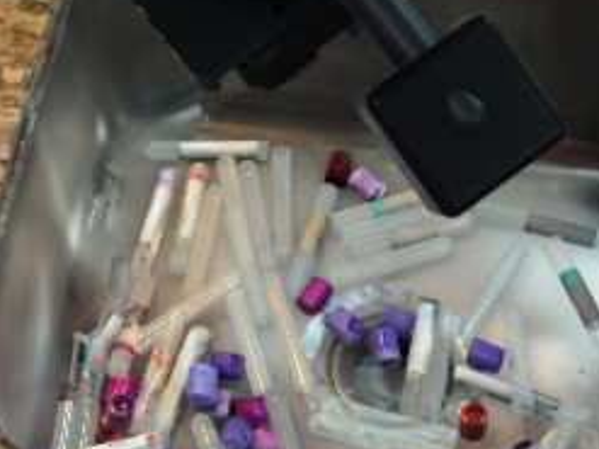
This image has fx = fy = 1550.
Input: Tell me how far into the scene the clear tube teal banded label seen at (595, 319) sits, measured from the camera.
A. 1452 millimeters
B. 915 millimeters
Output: B. 915 millimeters
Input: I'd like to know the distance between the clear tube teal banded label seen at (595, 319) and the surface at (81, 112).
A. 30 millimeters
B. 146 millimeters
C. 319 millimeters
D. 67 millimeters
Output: C. 319 millimeters
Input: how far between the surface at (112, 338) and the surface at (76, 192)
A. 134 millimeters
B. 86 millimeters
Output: B. 86 millimeters
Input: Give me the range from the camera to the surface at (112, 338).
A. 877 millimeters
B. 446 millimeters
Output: A. 877 millimeters
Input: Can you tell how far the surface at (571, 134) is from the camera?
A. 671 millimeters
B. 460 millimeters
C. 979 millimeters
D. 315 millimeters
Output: C. 979 millimeters
